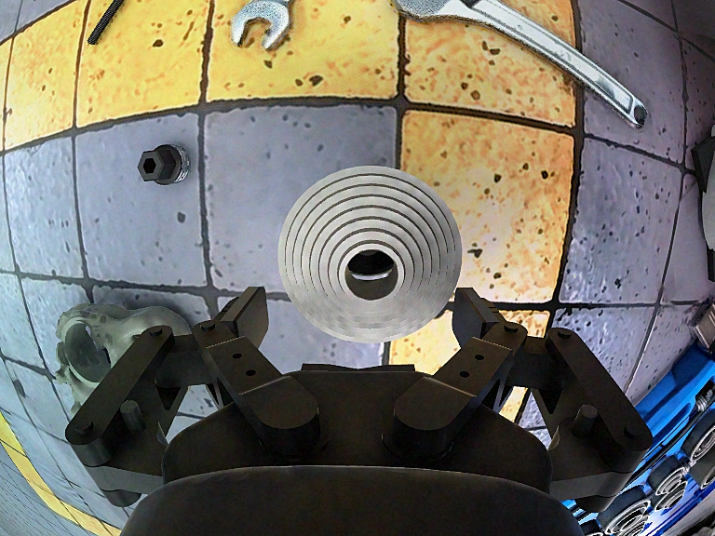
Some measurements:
<question>Find the distance between the black rod at [101, 21] and the camera. (in centimetres) No need to be exact. Say it as you would aloud.</question>
<answer>Nineteen centimetres</answer>
<question>Is the black hex fitting at [168, 164] or point [326, 304] the nearer one?</question>
<answer>Point [326, 304]</answer>
<question>Looking at this photo, is the silver adjustable wrench at [503, 14] or the silver disc at [359, 193] farther from where the picture was taken?</question>
<answer>The silver adjustable wrench</answer>
<question>delta depth point [141, 54] vs point [236, 376] in centimetres? No need to be exact. Say it as you would aloud.</question>
<answer>Fourteen centimetres</answer>
